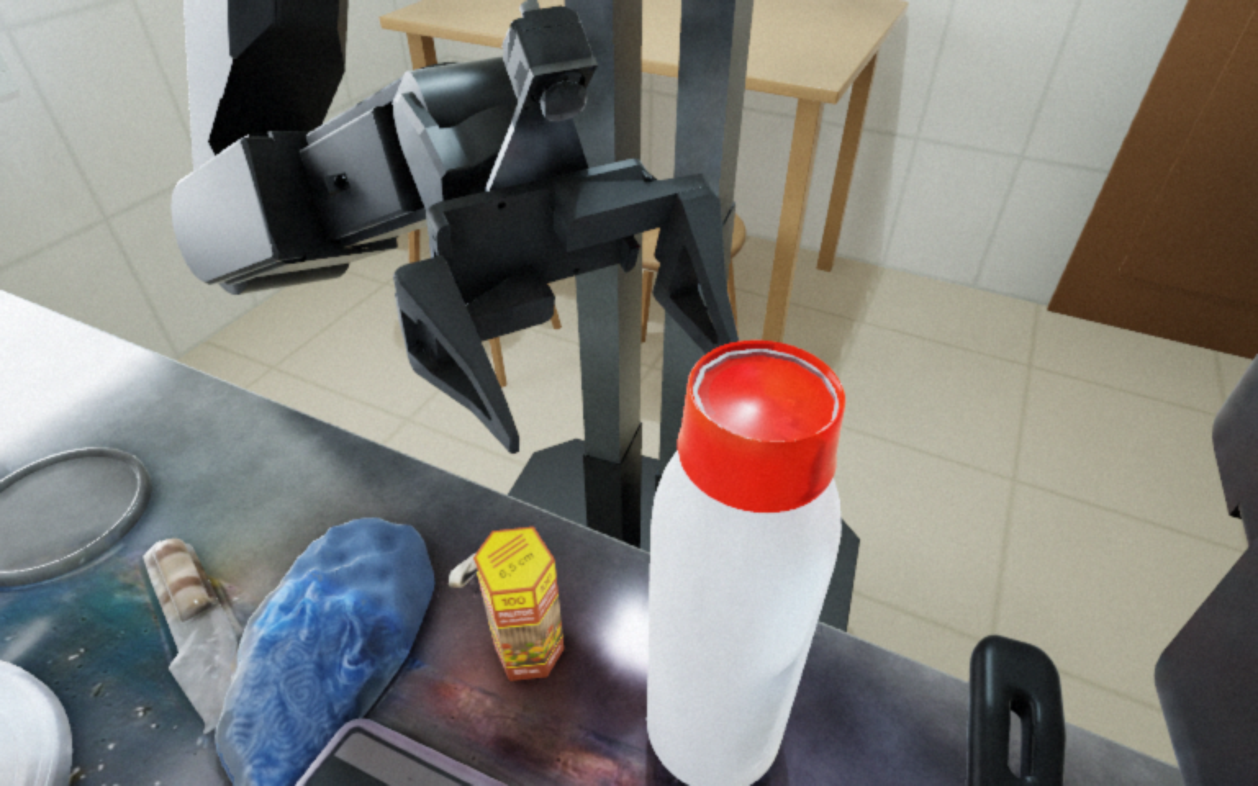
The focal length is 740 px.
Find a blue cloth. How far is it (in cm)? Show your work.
Pixel: (302, 626)
Opposite edges: (259, 606), (378, 698)
Size in the image = √((378 - 259)² + (698 - 606)²) = 150 px
True size ≈ 8.2 cm
Distance from the camera = focal length · true size / size in the image = 740 · 8.2 / 150 = 40.5 cm
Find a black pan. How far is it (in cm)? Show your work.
Pixel: (1004, 685)
Opposite edges: (968, 709), (1064, 709)
Size in the image = 1064 - 968 = 96 px
True size ≈ 3.1 cm
Distance from the camera = focal length · true size / size in the image = 740 · 3.1 / 96 = 23.9 cm
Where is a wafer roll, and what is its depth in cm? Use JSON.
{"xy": [192, 618], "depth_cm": 40.5}
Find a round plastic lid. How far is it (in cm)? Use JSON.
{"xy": [76, 521], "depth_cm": 46.0}
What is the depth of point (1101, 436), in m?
1.763
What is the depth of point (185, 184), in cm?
54.6
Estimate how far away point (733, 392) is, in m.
0.223
